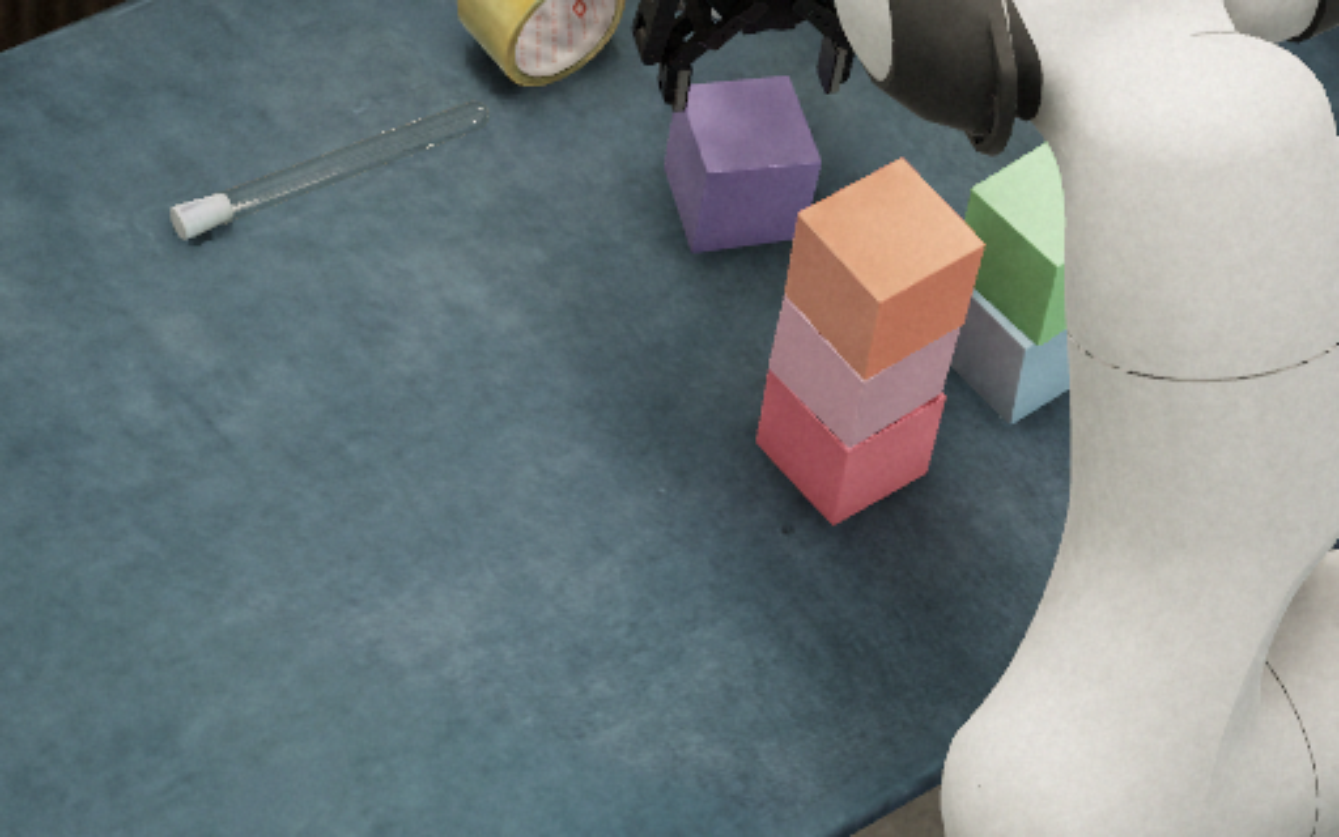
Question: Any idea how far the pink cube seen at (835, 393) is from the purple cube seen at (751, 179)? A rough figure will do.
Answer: 0.2 metres

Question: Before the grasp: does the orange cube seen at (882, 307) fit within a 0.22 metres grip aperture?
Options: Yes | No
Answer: Yes

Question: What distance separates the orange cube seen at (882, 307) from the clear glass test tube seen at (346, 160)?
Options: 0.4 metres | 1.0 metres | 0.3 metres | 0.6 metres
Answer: 0.4 metres

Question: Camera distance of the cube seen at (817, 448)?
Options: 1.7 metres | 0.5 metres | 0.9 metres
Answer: 1.7 metres

